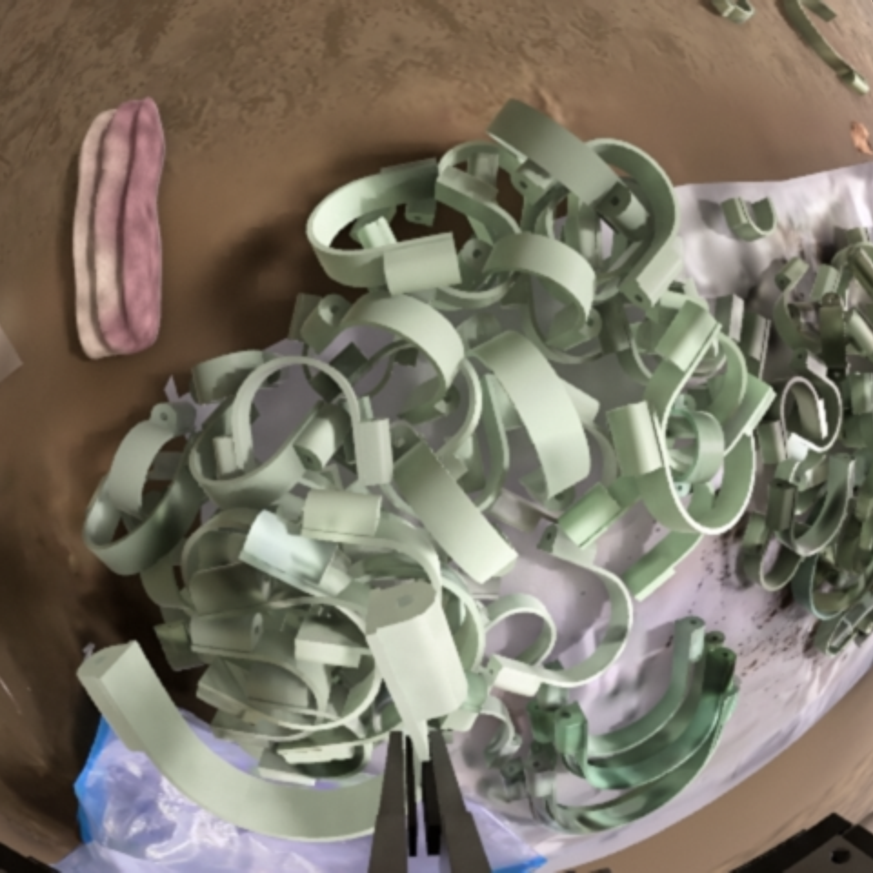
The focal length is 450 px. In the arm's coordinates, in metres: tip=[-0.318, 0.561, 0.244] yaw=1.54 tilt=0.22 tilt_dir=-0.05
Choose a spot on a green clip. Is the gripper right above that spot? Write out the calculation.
Green clip: pixel (661, 257)
Where the gripper would land: (406, 568)
Offset right in the image: about 0.114 m
Offset up in the image: about 0.174 m
Image right, in the arm's axes = (cos(yaw), sin(yaw)) = (cos(1.54), sin(1.54)) = (0.031, 1.000)
Image up, in the arm's axes = (-sin(yaw), cos(yaw)) = (-1.000, 0.031)
Move = offset right * image right + offset up * image up = 0.114 * (0.031, 1.000) + 0.174 * (-1.000, 0.031) = (-0.170, 0.119) m
Target = tip + move = (-0.318, 0.561) + (-0.170, 0.119) = (-0.488, 0.680) m
Length of the move = sqrt((-0.170)^2 + 0.119^2) = 0.208 m
Lined up (within 0.02 m)? 0.208 >= 0.02, so no
